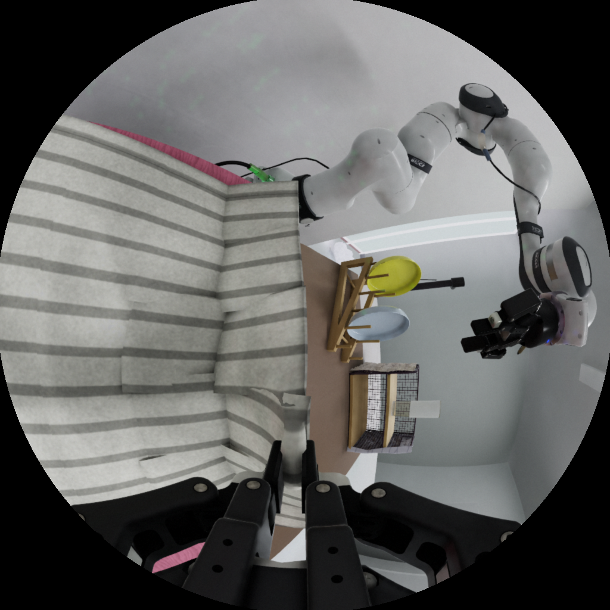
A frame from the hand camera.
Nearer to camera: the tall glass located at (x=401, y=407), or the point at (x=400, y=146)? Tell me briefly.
The point at (x=400, y=146), by the look of it.
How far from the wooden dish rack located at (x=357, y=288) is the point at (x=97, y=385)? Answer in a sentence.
It's about 612 mm.
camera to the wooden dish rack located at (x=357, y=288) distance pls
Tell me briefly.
Somewhere near 614 mm.
